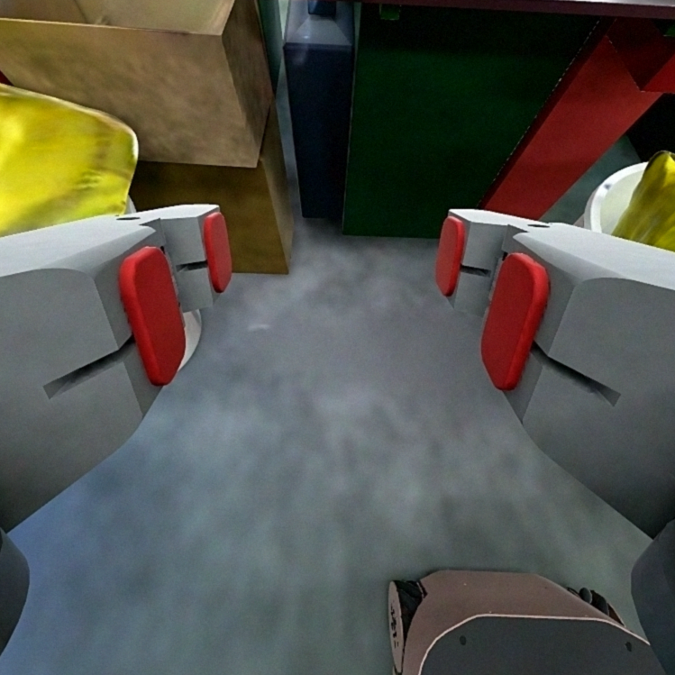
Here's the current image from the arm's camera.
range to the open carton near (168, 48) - 15.0 inches
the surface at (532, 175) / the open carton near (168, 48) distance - 37.2 inches
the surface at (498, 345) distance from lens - 2.8 inches
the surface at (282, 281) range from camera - 41.6 inches
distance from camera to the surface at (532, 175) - 31.7 inches
